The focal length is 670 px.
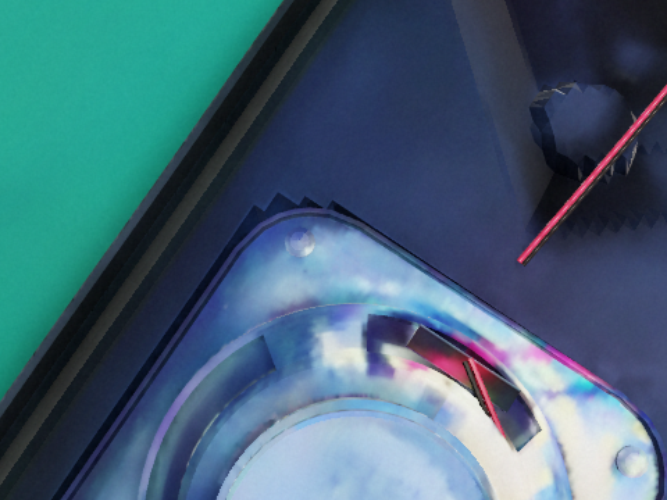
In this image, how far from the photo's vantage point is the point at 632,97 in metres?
0.164

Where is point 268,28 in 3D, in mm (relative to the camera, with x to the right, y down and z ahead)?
(-14, -49, 151)

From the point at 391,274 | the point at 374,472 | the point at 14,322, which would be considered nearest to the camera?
the point at 374,472

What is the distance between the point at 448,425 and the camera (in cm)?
11.8

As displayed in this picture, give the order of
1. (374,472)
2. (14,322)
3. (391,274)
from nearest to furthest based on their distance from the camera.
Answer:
(374,472) < (391,274) < (14,322)

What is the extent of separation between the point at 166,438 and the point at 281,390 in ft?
0.091

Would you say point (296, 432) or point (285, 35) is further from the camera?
point (285, 35)

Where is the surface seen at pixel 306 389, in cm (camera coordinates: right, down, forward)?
(-0.5, 2.5, 12.0)

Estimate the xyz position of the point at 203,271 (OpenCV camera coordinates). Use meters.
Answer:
(-0.027, 0.005, 0.139)

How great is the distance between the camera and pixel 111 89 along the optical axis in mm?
170

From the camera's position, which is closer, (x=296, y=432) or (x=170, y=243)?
(x=296, y=432)

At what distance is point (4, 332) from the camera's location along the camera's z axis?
0.530 ft

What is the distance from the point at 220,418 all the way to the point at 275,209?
4.7 centimetres

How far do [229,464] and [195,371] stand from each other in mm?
24

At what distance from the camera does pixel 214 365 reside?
130mm

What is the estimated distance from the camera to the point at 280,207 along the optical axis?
0.475 ft

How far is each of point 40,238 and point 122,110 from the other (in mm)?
38

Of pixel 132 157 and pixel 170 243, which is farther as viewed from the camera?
pixel 132 157

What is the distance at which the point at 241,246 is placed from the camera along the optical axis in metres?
0.138

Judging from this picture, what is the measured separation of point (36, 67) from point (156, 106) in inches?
1.27

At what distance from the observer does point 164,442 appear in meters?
0.129

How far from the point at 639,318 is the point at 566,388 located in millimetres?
22

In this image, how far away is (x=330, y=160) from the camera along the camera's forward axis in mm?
143
